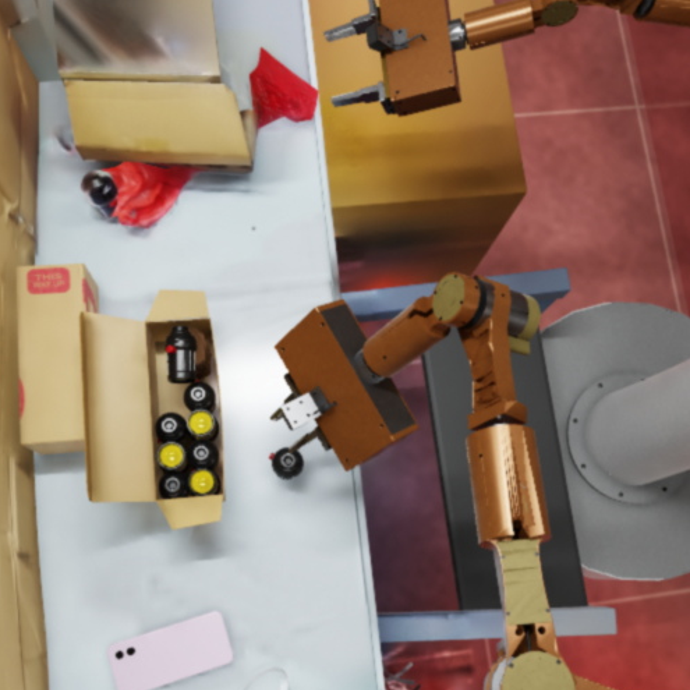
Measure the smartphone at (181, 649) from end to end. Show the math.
Physical span ~ 14.4 cm
Edges: (113, 672), (228, 634)
Span in the image = sqrt((228 - 113)**2 + (672 - 634)**2) = 121 px
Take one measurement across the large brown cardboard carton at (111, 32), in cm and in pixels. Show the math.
Physical span ~ 18.9 cm
Edges: (55, 37), (214, 24)
Span in the image = sqrt((214 - 55)**2 + (37 - 24)**2) = 160 px
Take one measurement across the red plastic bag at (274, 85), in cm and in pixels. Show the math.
Physical span ~ 8.0 cm
Edges: (251, 88), (307, 82)
Span in the image = sqrt((307 - 251)**2 + (88 - 82)**2) = 56 px
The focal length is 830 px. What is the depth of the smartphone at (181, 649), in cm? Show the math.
Depth = focal length * physical span / span in the image = 830 * 14.4 / 121 = 98.8 cm
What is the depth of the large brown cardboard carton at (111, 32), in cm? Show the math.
Depth = focal length * physical span / span in the image = 830 * 18.9 / 160 = 98.0 cm
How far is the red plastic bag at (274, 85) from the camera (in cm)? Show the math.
Depth = focal length * physical span / span in the image = 830 * 8.0 / 56 = 118.6 cm
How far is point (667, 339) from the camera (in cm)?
161.5
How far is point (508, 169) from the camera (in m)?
1.446
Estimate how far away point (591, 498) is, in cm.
154.2
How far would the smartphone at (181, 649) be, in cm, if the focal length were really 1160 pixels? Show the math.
Depth = focal length * physical span / span in the image = 1160 * 14.4 / 121 = 138.0 cm
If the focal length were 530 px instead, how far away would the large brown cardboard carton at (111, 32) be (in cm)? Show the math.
Depth = focal length * physical span / span in the image = 530 * 18.9 / 160 = 62.6 cm
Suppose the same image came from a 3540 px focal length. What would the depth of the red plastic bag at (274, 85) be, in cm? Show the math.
Depth = focal length * physical span / span in the image = 3540 * 8.0 / 56 = 505.7 cm
